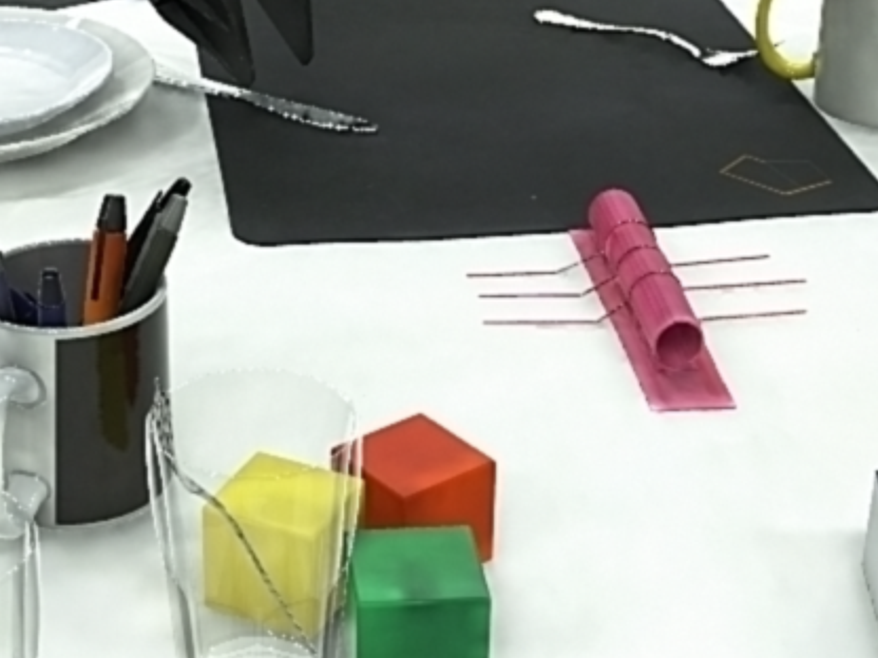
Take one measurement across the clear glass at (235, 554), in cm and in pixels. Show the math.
Physical span ≈ 6.9 cm
Edge pixels: (160, 554), (349, 554)
Span in pixels = 349 - 160 = 189 px
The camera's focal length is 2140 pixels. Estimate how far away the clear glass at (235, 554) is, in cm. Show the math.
Distance from the camera = focal length × physical span / span in pixels = 2140 × 6.9 / 189 = 78.1 cm
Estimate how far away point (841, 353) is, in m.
1.05
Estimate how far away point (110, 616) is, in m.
0.87
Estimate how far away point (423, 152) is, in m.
1.28
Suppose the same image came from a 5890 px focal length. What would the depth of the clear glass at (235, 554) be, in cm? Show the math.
Distance from the camera = focal length × physical span / span in pixels = 5890 × 6.9 / 189 = 215.0 cm
